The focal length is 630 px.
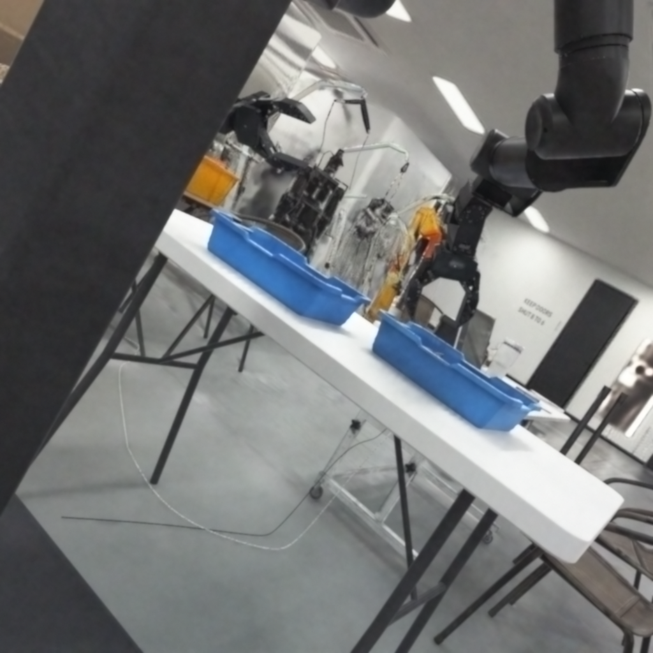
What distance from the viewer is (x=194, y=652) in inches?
53.67

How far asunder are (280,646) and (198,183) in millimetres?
1645

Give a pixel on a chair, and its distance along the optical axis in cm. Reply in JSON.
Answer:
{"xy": [617, 601], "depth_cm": 187.2}

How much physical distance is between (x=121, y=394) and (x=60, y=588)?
1.41 m

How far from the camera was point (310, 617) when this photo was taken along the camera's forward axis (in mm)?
1704

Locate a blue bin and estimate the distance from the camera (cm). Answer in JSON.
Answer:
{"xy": [275, 268], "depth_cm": 117.0}

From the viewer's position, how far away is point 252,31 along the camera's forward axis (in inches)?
26.13

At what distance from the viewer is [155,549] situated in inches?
63.55

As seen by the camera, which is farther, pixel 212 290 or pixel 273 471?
pixel 273 471

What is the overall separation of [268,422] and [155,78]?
2382 millimetres

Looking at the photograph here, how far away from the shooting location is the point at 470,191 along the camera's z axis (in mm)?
1028

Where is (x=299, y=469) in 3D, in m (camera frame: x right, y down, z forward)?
(-0.112, 0.589, 2.590)

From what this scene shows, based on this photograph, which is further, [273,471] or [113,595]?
[273,471]

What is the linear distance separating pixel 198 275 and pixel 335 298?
25.8 cm

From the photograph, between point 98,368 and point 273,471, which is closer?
point 98,368

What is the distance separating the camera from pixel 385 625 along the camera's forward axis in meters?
1.04

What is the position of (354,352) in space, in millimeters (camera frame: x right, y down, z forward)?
(50, 47, 1121)

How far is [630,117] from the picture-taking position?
737 mm

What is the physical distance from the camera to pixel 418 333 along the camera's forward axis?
138.2 centimetres
